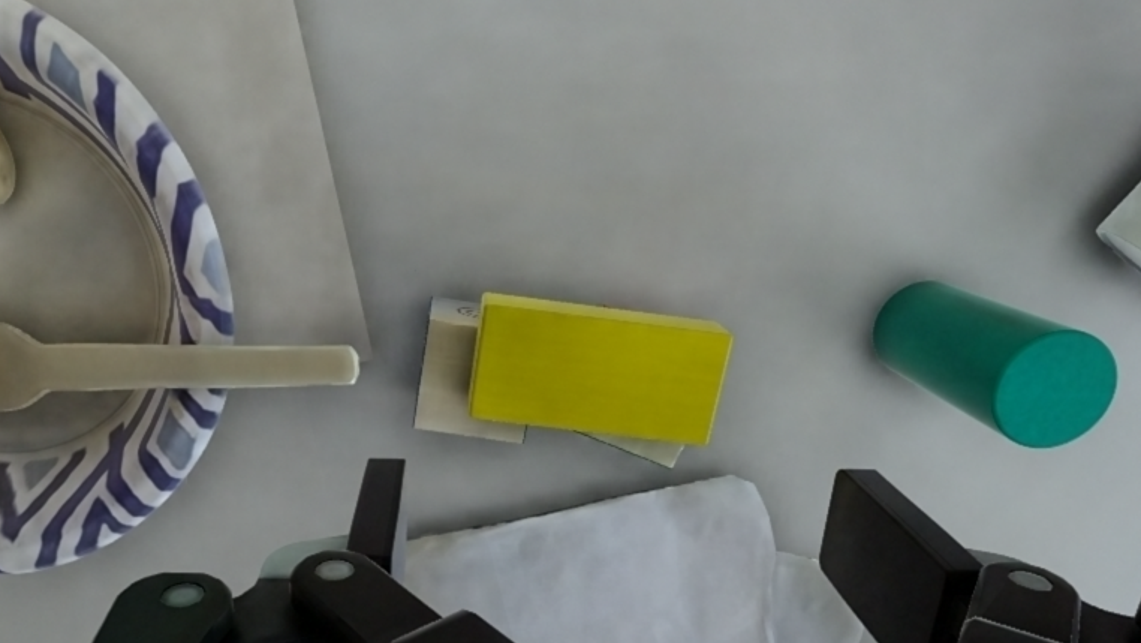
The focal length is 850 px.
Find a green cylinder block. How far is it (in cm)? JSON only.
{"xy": [1035, 379], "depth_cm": 19.2}
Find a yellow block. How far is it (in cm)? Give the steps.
Pixel: (667, 396)
Opposite edges: (474, 354), (721, 386)
Span in the image = √((721 - 474)² + (386 - 354)²) = 249 px
True span ≈ 6.0 cm
Depth = focal length · true span / span in the image = 850 · 6.0 / 249 = 20.5 cm
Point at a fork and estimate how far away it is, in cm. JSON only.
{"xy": [15, 361], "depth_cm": 22.9}
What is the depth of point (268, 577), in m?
0.121
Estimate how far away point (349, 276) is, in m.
0.238
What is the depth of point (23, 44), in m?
0.187
